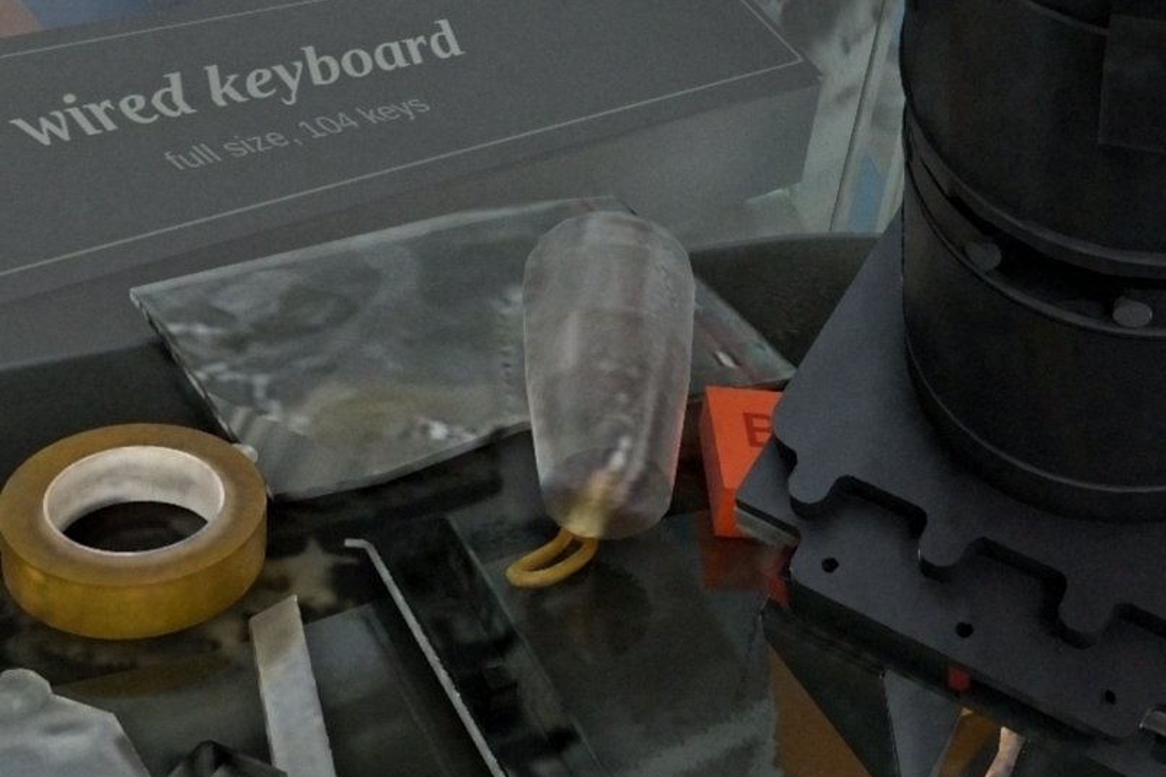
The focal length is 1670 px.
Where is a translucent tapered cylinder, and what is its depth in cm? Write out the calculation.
Position in the image: (615, 314)
Opposite edges: (525, 375), (690, 375)
Apparent size = 690 − 525 = 165 px
Actual size ≈ 3.8 cm
Depth = focal length × actual size / apparent size = 1670 × 3.8 / 165 = 38.5 cm
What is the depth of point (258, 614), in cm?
33.1
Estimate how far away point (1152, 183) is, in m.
0.16
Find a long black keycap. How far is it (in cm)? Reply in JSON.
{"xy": [470, 641], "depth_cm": 33.6}
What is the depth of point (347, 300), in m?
0.43
